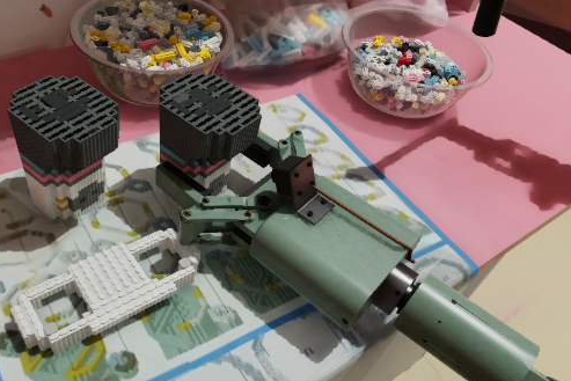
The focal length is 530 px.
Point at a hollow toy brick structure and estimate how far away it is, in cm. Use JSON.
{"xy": [199, 118], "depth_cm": 39.3}
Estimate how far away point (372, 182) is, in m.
0.52
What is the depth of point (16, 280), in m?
0.40
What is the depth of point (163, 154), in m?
0.43
